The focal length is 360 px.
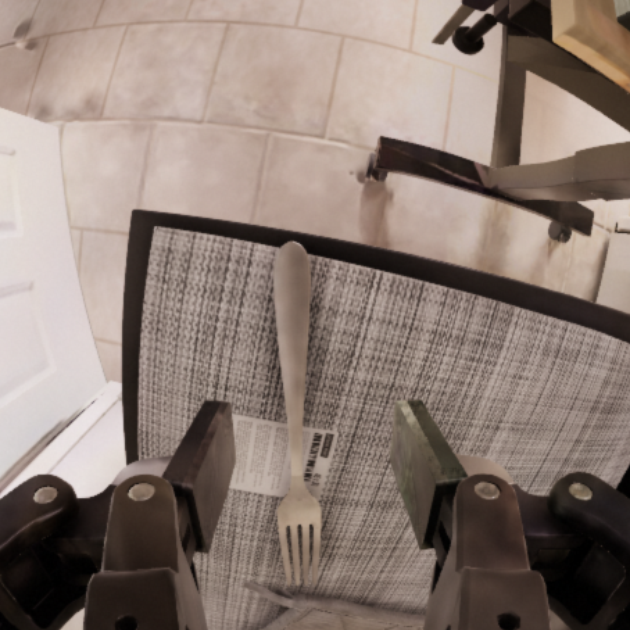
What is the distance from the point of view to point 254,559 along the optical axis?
182 mm

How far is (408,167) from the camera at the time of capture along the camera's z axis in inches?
28.20

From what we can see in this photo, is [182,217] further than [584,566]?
Yes

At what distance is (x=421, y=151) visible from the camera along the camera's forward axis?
2.323 feet

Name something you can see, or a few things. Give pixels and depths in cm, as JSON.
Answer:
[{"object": "silver fork", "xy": [293, 515], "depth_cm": 17.0}]

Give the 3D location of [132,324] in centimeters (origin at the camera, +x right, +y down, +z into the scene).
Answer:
(-8.1, 0.4, 14.7)

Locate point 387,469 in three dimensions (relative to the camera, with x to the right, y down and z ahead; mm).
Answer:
(37, 77, 168)

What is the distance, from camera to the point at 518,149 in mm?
709

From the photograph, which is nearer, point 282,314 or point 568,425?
point 282,314

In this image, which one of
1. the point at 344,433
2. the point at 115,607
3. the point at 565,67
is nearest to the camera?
the point at 115,607

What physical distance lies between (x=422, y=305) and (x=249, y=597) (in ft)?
0.73

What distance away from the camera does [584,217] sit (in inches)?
29.27

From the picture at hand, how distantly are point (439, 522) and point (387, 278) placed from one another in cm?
10.0

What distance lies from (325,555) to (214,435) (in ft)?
0.52

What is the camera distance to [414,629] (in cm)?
19.9

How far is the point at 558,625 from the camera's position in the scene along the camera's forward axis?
9.93 inches

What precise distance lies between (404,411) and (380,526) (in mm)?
128

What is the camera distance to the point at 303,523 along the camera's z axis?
0.17 meters
